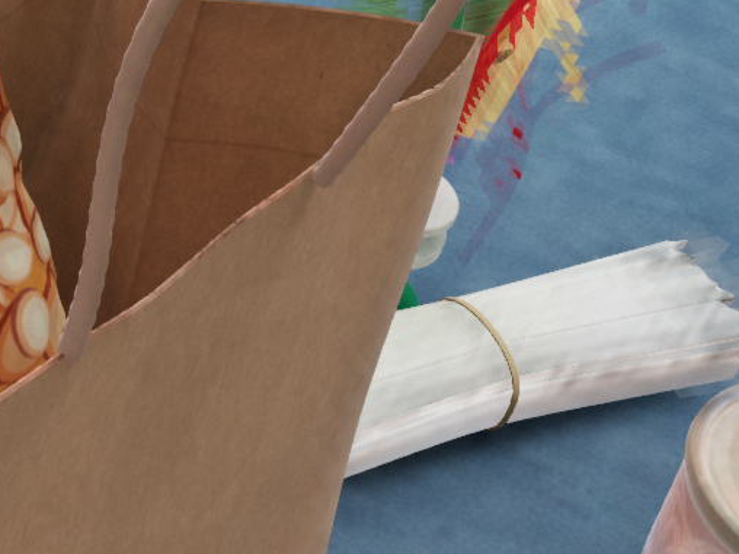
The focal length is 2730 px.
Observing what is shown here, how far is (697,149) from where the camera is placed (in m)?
1.002

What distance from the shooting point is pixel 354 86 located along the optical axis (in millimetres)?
522

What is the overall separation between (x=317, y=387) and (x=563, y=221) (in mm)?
423

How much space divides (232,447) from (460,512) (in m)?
0.319

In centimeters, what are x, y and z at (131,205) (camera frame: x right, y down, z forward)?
(-4.8, -1.4, 54.7)

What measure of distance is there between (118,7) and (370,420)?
11.07 inches

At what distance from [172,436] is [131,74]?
0.117m

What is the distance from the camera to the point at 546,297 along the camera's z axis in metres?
0.850

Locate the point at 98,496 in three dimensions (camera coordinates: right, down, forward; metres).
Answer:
(-0.045, 0.036, 0.453)

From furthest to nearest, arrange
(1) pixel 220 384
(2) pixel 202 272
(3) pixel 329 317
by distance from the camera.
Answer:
1. (3) pixel 329 317
2. (1) pixel 220 384
3. (2) pixel 202 272

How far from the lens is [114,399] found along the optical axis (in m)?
0.438

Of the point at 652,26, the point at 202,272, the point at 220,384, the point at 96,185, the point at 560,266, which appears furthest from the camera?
the point at 652,26

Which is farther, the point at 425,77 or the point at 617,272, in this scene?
the point at 617,272

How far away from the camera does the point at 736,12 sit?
3.566ft

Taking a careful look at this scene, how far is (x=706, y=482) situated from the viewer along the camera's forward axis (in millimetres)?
718

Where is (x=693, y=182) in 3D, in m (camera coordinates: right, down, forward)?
(0.117, -0.034, 0.984)

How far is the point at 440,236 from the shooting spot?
2.814 feet

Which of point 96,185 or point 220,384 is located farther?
point 220,384

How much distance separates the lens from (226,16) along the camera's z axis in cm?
50.3

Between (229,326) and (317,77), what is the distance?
7.0 cm

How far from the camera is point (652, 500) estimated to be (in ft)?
2.764

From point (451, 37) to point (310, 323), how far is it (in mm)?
61

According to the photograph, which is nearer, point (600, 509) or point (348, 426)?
point (348, 426)
